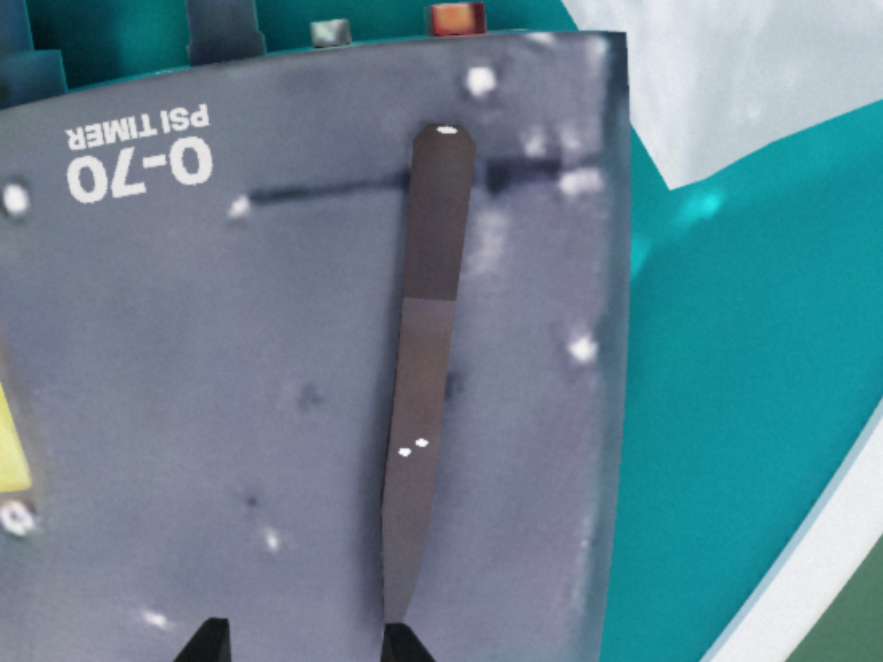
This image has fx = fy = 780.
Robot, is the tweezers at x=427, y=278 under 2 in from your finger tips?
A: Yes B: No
B
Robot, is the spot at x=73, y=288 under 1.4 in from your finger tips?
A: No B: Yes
A
